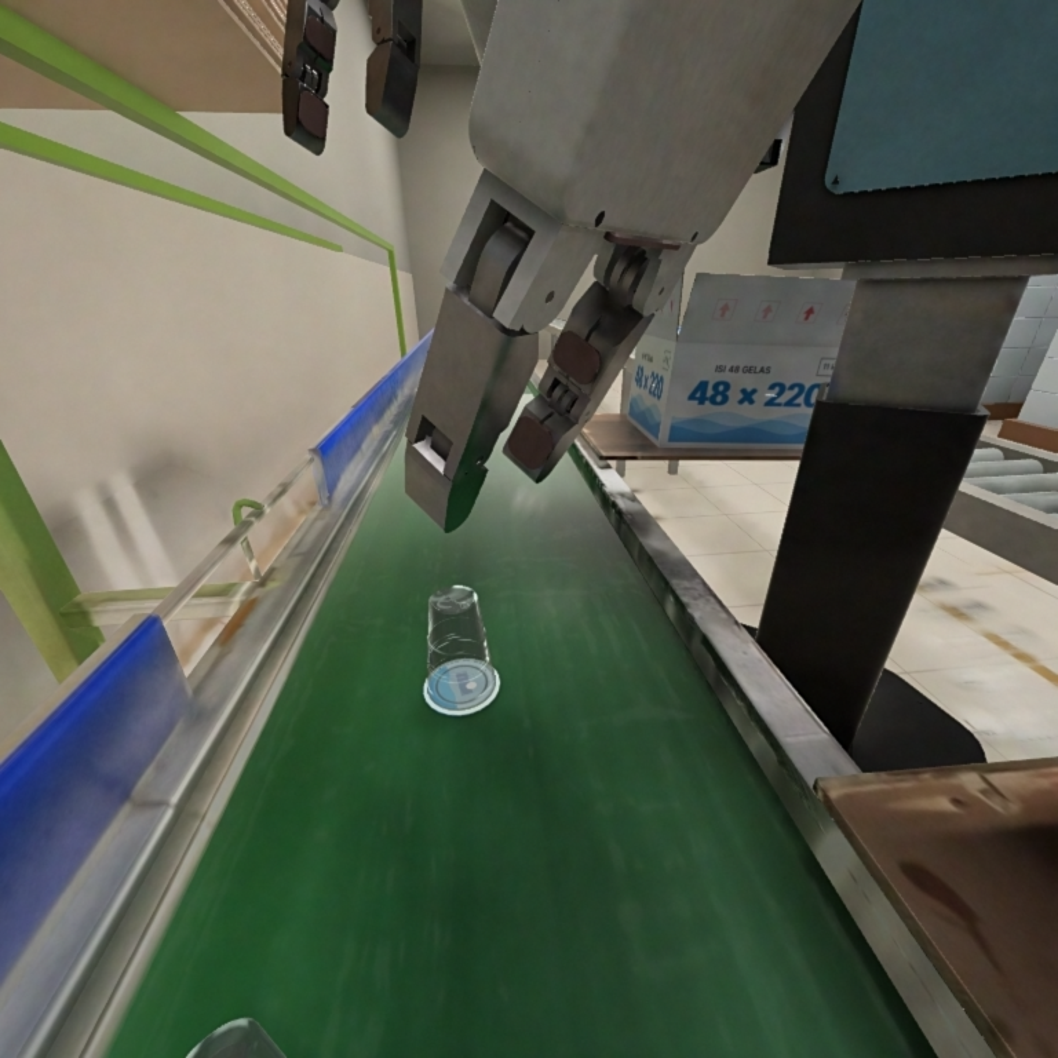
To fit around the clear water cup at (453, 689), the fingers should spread 5 centimetres.
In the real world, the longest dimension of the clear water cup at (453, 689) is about 10 centimetres.
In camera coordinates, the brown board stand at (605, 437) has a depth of 87 centimetres.
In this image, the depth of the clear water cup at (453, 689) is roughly 36 centimetres.
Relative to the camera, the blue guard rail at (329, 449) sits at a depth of 66 centimetres.
